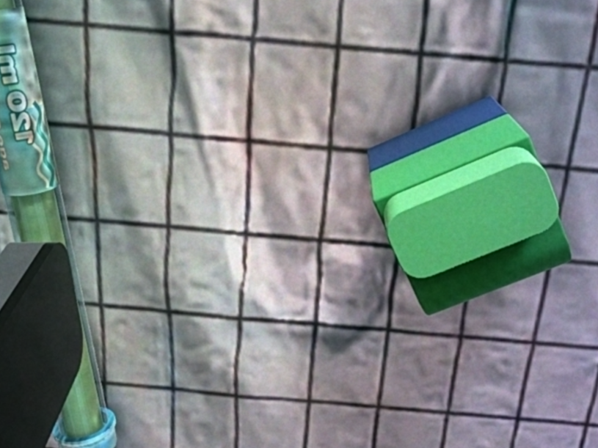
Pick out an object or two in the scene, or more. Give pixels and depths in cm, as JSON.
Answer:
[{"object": "green blue block", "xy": [438, 213], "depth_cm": 26.7}]

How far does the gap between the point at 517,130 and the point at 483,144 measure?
13 millimetres

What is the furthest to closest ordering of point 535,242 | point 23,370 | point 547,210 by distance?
point 535,242 > point 547,210 > point 23,370

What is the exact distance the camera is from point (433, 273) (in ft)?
0.902

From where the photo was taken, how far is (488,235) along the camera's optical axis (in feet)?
0.881

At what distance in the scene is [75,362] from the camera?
11.4cm

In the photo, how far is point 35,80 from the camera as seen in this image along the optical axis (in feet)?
1.116

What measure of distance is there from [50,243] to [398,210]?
178mm

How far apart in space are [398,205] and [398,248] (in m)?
0.016

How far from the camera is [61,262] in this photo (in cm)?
10.8

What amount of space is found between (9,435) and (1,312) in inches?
0.57

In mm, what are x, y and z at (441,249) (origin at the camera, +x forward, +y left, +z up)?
(272, -51, -9)

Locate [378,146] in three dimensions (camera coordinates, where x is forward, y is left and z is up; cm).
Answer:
(35.3, -3.7, 3.6)

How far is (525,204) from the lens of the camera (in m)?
0.264

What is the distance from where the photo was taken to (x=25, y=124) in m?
0.338

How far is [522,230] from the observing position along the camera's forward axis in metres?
0.267

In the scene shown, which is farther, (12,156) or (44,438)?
(12,156)

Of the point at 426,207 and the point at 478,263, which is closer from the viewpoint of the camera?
the point at 426,207
